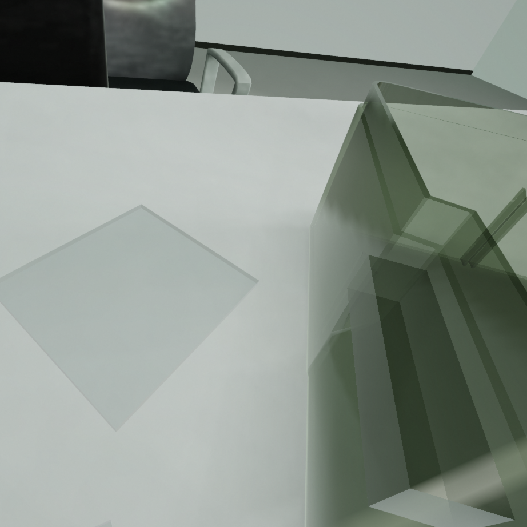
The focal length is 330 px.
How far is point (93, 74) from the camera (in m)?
0.278
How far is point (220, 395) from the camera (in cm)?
7.2
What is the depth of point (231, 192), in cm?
13.0
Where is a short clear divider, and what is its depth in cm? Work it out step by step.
Pixel: (137, 307)
Edge pixels: (50, 358), (189, 235)
Apparent span = sqrt((189 - 50)^2 + (358 - 235)^2) = 186 px
Real span: about 4.9 cm
Distance from the camera = focal length * real span / apparent span = 330 * 4.9 / 186 = 8.7 cm
